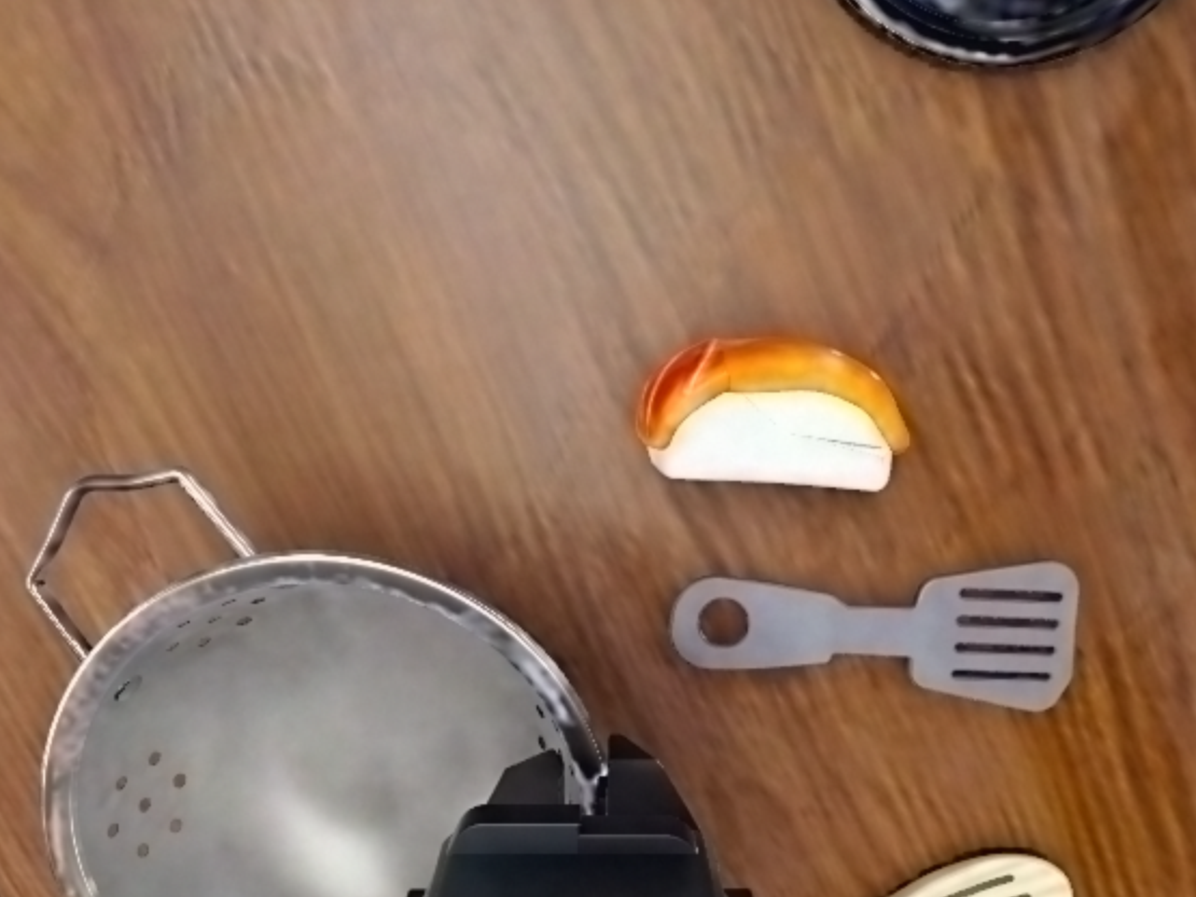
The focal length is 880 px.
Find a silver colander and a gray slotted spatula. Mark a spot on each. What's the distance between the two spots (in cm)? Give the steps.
Silver colander: pixel (328, 665), depth: about 17.3 cm
Gray slotted spatula: pixel (791, 611), depth: about 21.3 cm
Offset across the image: about 10.1 cm
Depth offset = 21.3 - 17.3 = 4.0 cm
Straight-line distance = sqrt(offset across the image^2 + depth offset^2) = sqrt(10.1^2 + 4.0^2) = 10.9 cm
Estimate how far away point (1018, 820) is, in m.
0.226
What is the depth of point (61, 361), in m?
0.208
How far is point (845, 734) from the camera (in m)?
0.223
